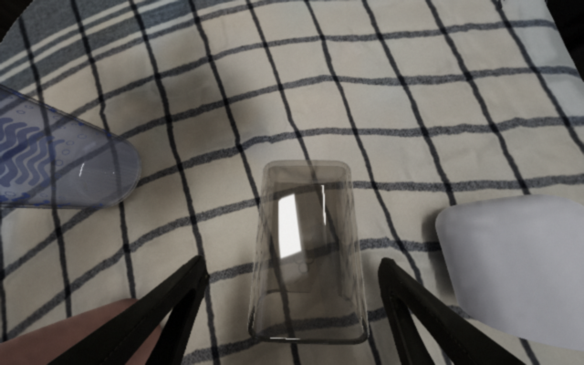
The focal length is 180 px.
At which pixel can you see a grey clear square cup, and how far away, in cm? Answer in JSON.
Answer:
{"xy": [327, 265], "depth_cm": 9.0}

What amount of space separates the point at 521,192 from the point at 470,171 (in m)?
0.04

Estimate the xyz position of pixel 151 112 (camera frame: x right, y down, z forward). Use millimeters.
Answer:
(-143, -71, 182)

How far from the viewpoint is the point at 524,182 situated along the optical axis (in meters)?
0.15

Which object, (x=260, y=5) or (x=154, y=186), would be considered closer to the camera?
(x=154, y=186)

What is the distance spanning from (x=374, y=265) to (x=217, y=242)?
0.13m

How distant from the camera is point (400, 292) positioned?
7.5 cm

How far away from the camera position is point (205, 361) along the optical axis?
0.14m

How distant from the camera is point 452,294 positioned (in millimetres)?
139

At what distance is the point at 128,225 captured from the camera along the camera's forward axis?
0.16 meters

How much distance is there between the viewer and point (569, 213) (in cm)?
8.6

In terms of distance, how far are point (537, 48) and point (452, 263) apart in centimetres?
22.6

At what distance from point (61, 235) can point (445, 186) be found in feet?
1.12

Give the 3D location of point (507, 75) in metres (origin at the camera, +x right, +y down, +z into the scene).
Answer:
(0.202, -0.100, 0.168)

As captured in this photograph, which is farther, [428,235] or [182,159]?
[182,159]

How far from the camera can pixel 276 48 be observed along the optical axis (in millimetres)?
188

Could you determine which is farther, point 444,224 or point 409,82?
point 409,82

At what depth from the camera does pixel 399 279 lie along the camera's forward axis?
76 millimetres
